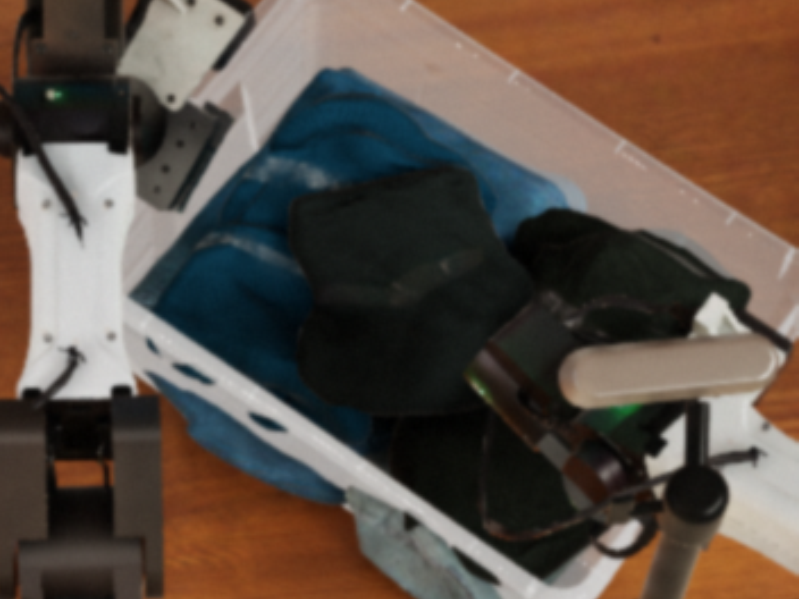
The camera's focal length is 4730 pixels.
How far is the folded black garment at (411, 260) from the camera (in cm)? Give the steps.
True size ≈ 15.3 cm
Edge pixels: (406, 172), (420, 415)
Size in the image = √((420 − 406)² + (415 − 172)²) = 243 px
Depth = focal length × true size / size in the image = 4730 × 15.3 / 243 = 297.8 cm
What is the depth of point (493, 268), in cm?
283.1
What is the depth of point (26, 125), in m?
2.60
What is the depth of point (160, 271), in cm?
290.2
